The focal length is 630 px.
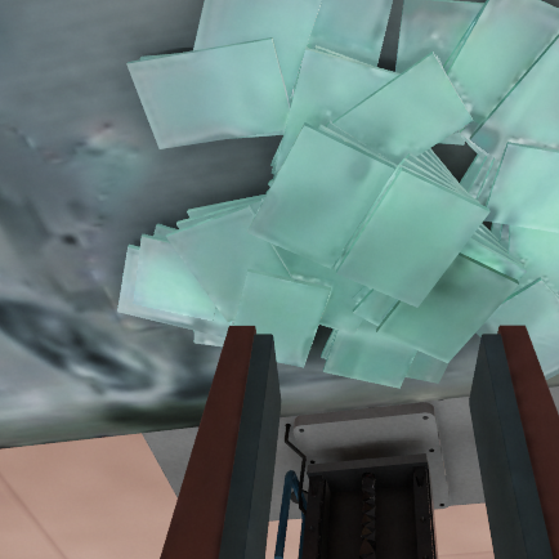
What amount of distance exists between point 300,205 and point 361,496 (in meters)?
0.68

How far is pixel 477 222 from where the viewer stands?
0.474 feet

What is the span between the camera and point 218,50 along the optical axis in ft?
0.46

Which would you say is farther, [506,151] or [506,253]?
[506,253]

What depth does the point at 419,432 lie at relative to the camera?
75.8cm

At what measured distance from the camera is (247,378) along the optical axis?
0.325 ft

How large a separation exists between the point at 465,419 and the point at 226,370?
71.5cm

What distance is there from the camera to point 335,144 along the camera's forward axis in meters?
0.14

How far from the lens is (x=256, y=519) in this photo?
0.09 meters

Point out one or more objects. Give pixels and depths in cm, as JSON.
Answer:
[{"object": "green spacer", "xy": [425, 224], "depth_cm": 14.7}]

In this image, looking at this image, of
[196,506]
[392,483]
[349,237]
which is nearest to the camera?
[196,506]

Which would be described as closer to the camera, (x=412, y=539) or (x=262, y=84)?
(x=262, y=84)

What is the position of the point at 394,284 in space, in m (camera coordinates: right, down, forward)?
(0.029, 0.001, 0.159)

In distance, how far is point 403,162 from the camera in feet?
0.47

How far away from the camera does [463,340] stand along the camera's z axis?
176 millimetres

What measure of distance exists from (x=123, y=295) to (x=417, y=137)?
0.10 metres

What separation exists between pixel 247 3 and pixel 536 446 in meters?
0.11

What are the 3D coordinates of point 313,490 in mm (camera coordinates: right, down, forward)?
(41, 237, 750)
